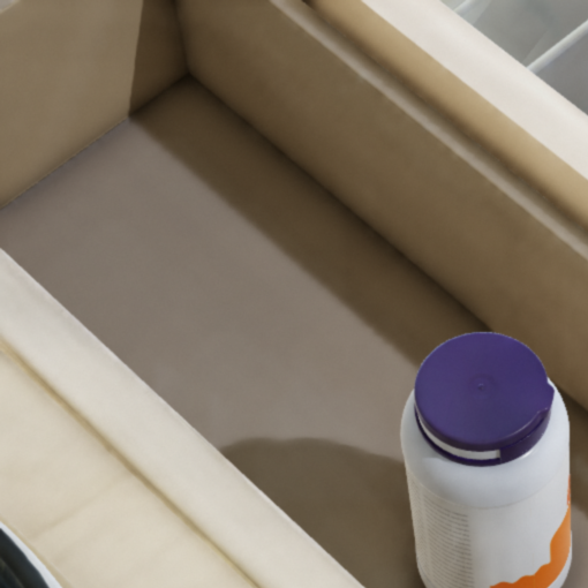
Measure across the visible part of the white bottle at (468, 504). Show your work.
Real size ≈ 4.8 cm
Edge pixels: (411, 509), (569, 496)
Apparent size = √((569 − 411)² + (509 − 496)²) = 159 px
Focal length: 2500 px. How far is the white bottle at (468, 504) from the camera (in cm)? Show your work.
Distance = focal length × real size / apparent size = 2500 × 4.8 / 159 = 75.5 cm
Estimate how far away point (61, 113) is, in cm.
87.7
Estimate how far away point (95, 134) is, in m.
0.899
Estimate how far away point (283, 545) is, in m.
0.651
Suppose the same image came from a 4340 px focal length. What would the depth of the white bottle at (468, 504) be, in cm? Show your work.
Distance = focal length × real size / apparent size = 4340 × 4.8 / 159 = 131.0 cm
